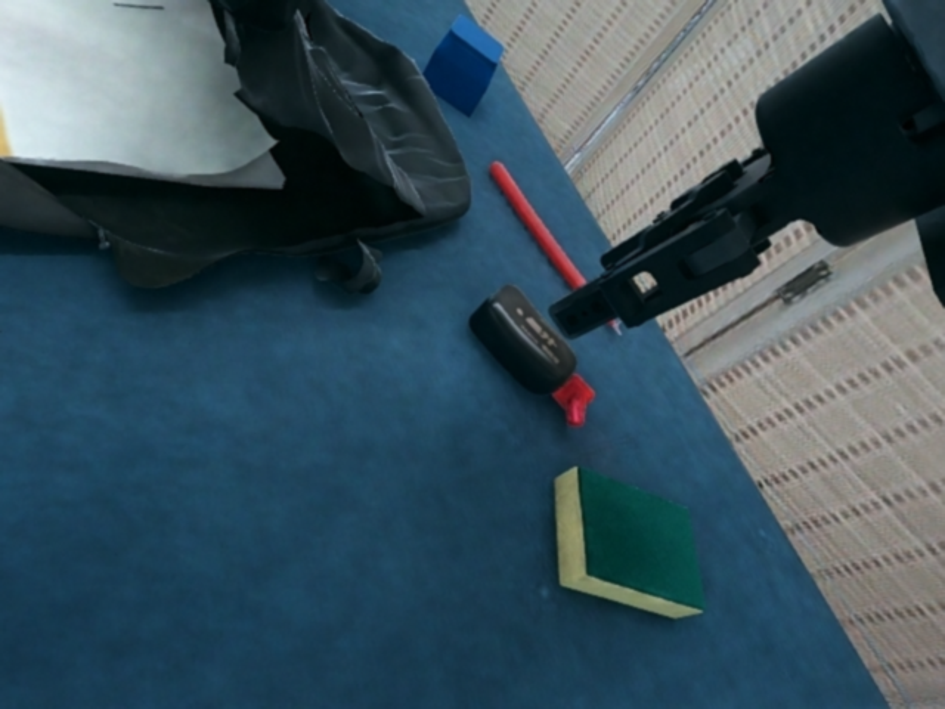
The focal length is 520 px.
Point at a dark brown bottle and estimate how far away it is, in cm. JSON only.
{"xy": [529, 341], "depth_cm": 36.5}
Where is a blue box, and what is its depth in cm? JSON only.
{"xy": [461, 68], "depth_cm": 52.4}
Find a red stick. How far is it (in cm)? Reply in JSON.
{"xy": [535, 220], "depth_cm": 49.2}
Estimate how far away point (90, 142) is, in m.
0.276
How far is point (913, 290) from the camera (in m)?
0.439
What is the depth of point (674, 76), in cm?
69.7
